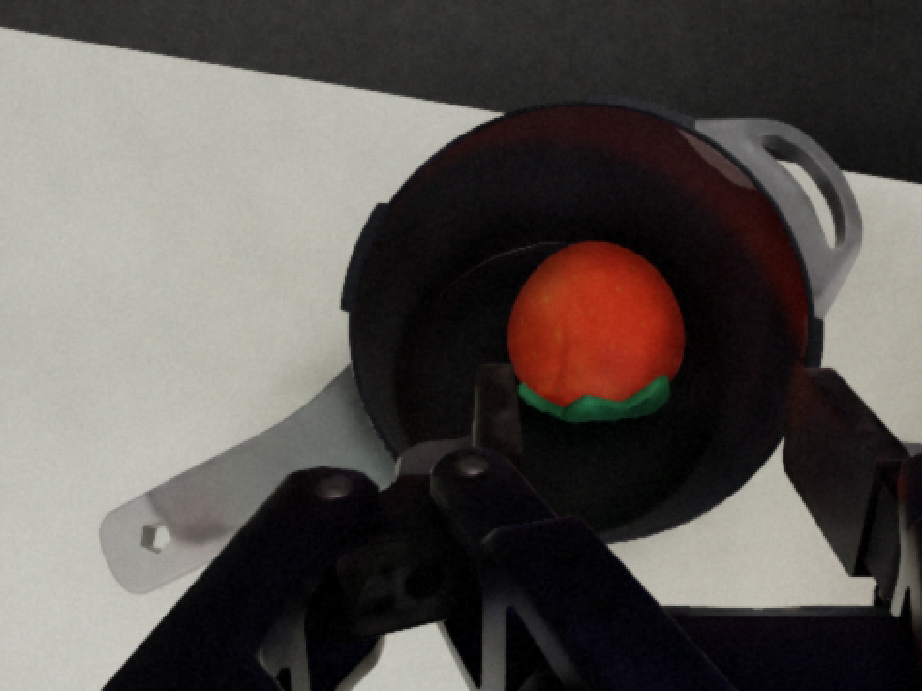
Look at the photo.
How far apart are the fingertips and the round red-orange toy @ x=595, y=366, in cm? A rough figure will do. Spell it out.

Eight centimetres

What vertical correction in the tool frame aligns the tool tip with the spot at x=177, y=519, in cm? A rough figure will do. Spell it out.

Down: five centimetres

In the wrist camera's image, what's the vertical gap between the spot at x=258, y=479 and the gripper's pointing direction, in cm? A rough figure will do. Spell it out.

Down: four centimetres

tool tip to the spot at x=599, y=479, distance please
Report lengths in cm. A rough figure will do. Spell it out.

Thirteen centimetres

How far left or right should I steer the arm to line up with the spot at x=258, y=479, in cm? A rough figure will do. Spell it out.

Left: nine centimetres

